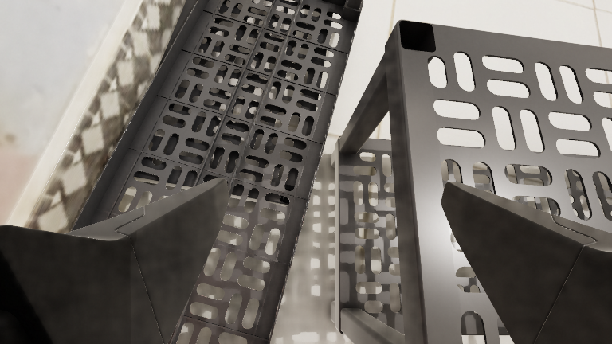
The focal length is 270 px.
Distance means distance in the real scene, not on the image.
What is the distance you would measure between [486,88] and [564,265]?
0.140 meters

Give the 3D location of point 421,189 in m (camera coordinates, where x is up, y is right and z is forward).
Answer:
(-0.009, 0.060, 0.142)

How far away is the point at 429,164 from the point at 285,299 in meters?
0.258

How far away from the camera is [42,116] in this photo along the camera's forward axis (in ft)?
0.811

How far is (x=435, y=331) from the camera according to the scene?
12.1 centimetres

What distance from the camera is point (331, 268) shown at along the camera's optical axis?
0.346 meters

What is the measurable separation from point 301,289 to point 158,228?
0.976ft

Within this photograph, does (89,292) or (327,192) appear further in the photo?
(327,192)

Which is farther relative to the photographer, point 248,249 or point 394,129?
point 248,249

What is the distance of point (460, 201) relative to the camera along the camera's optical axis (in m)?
0.095

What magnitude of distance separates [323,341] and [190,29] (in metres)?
0.434

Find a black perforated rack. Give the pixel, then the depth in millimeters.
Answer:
(207, 10), 393 millimeters

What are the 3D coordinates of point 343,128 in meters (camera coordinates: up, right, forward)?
(0.065, 0.056, 0.408)

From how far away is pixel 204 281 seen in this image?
0.287 m

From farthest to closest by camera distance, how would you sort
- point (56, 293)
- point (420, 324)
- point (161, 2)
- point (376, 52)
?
point (376, 52), point (161, 2), point (420, 324), point (56, 293)

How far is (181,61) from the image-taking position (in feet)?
1.191

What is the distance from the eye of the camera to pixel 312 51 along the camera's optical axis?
39.1 cm

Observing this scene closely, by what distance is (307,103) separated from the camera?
374mm
